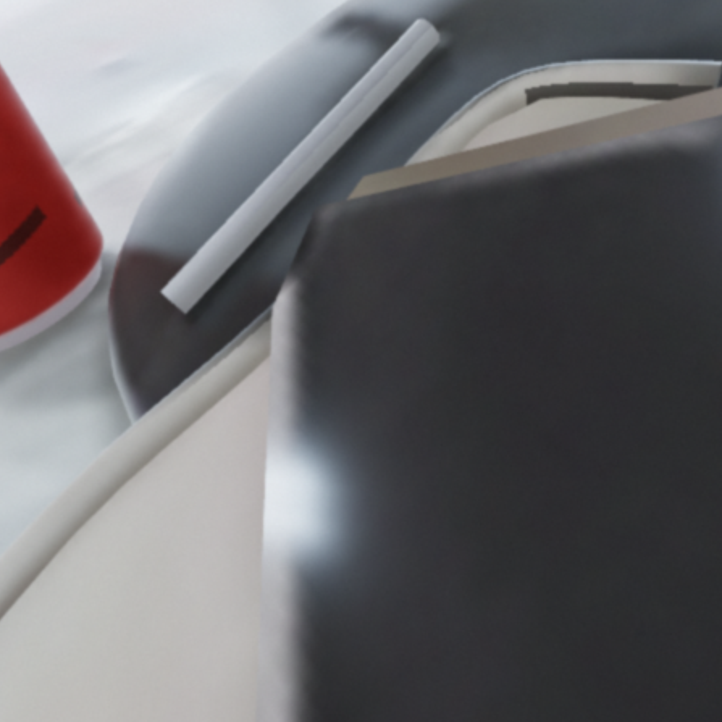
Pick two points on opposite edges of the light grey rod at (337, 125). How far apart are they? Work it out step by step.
Actual span: about 7.9 cm
Endpoints: (173, 302), (432, 24)
Span in pixels = sqrt((432 - 173)^2 + (302 - 24)^2) = 380 px
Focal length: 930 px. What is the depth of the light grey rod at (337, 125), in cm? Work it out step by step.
Depth = focal length * actual span / span in pixels = 930 * 7.9 / 380 = 19.3 cm
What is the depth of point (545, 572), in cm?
7.2
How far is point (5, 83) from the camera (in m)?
0.23
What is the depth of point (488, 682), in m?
0.07
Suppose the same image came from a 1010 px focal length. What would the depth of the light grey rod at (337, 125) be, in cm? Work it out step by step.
Depth = focal length * actual span / span in pixels = 1010 * 7.9 / 380 = 21.0 cm
